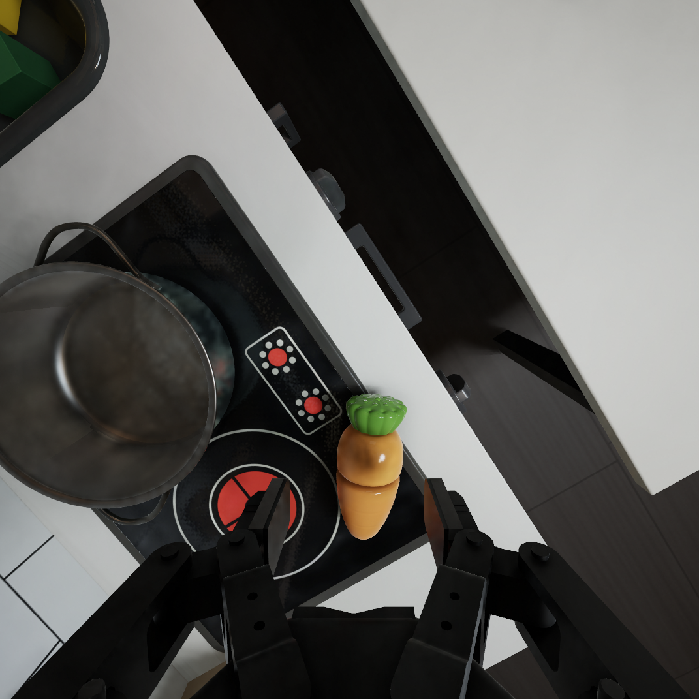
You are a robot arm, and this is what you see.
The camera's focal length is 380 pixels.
Relative to where the gripper currently aims, the green block near (x=5, y=86) lies 21 centimetres left and 21 centimetres up.
Relative to where the gripper currently aims, the pot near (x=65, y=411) lies 17 centimetres left and 2 centimetres up.
Relative to where the gripper currently aims, the oven door near (x=356, y=232) lies 0 centimetres left and 14 centimetres up.
Relative to where the gripper currently aims, point (x=652, y=361) lies 27 centimetres right and 2 centimetres up.
Relative to where the gripper currently aims, point (x=626, y=372) lies 25 centimetres right and 1 centimetre up.
Relative to where the gripper currently aims, point (x=460, y=399) lies 8 centimetres right and 1 centimetre up.
